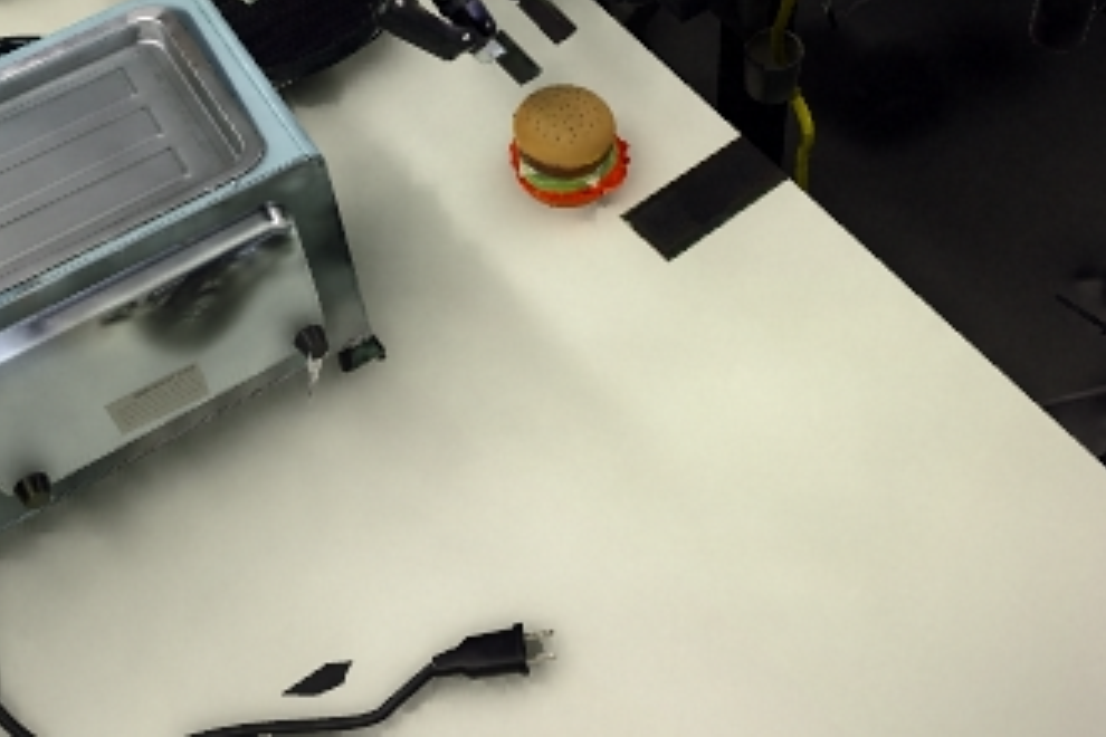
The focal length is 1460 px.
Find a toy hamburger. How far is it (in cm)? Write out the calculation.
Position in the image: (554, 162)
Edge pixels: (537, 90), (592, 200)
Span in the image = √((592 - 537)² + (200 - 90)²) = 123 px
Real span ≈ 8.3 cm
Distance = focal length · real span / span in the image = 1460 · 8.3 / 123 = 98.5 cm
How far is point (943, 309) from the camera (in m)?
1.84
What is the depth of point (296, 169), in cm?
77.1
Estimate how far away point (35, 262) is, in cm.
73.1
